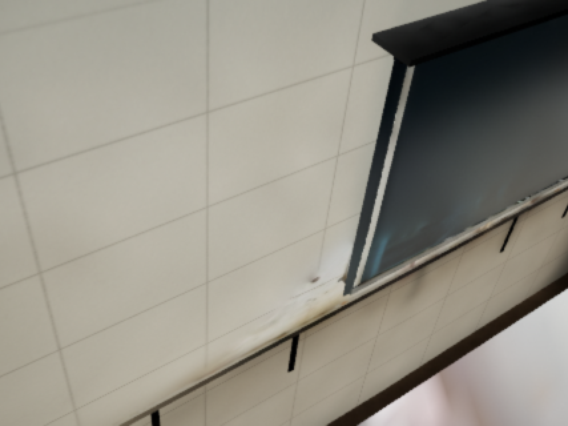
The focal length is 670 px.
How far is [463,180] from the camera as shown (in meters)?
2.442

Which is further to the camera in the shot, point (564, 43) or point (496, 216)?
point (496, 216)

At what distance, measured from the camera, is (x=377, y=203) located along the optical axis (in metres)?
2.172

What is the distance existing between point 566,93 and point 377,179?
93.5cm

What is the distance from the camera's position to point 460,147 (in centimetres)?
227.6

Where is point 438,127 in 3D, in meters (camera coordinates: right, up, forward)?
(0.486, 0.270, 2.110)

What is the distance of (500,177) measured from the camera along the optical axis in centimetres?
261.7

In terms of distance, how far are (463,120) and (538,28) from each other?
0.359m

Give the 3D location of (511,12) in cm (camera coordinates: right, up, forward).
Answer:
(65.7, 57.8, 193.3)

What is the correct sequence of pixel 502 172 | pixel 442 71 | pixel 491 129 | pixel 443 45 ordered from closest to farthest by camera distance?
pixel 443 45
pixel 442 71
pixel 491 129
pixel 502 172

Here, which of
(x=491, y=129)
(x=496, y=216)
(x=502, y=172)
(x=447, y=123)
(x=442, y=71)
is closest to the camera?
(x=442, y=71)

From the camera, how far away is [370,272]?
8.053ft

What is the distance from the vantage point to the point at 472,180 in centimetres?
248.7

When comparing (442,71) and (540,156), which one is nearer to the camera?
(442,71)

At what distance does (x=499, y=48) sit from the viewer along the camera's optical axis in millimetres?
2038

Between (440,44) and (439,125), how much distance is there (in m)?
0.394

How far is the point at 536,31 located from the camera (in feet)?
6.901

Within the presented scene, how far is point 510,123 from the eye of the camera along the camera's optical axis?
2380mm

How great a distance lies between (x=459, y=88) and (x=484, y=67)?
0.105 metres

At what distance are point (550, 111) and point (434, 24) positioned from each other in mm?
902

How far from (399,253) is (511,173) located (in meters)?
0.581

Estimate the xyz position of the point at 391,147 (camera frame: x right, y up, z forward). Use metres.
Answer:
(0.325, 0.198, 2.019)

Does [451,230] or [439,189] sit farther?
[451,230]
